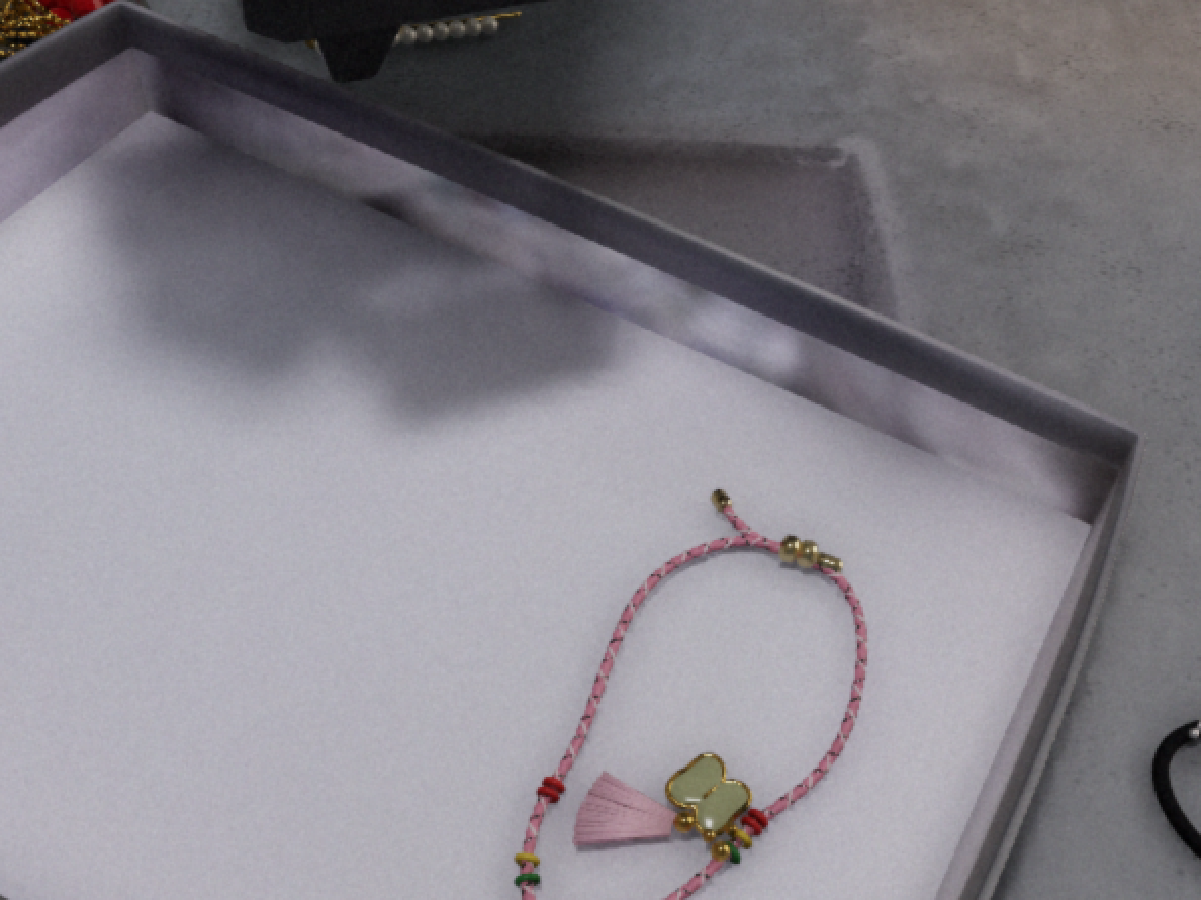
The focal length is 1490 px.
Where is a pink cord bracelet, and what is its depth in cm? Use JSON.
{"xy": [607, 799], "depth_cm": 30.9}
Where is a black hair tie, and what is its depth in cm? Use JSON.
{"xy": [1179, 822], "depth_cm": 32.4}
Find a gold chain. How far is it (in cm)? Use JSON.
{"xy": [57, 9], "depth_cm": 44.4}
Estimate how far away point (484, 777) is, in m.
0.31
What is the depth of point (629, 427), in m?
0.38
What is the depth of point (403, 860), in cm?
29.9
